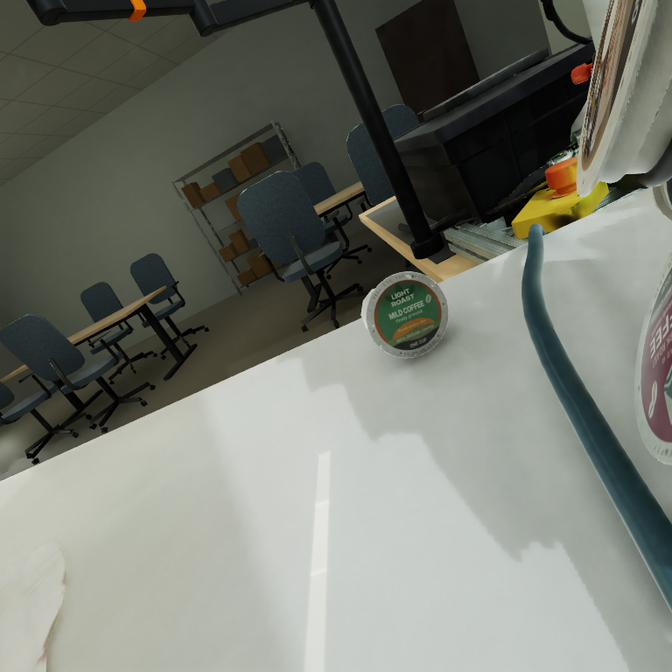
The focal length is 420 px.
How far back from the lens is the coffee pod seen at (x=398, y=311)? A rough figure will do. 0.24 meters.
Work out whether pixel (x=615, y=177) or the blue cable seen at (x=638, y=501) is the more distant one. The blue cable seen at (x=638, y=501).
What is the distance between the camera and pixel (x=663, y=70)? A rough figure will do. 0.05 meters.
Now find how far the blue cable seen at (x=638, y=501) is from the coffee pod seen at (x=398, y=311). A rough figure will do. 0.16 meters.
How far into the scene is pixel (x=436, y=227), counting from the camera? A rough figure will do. 0.79 meters.
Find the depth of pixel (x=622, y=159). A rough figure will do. 0.06 meters.
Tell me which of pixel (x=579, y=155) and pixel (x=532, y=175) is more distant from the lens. Pixel (x=532, y=175).
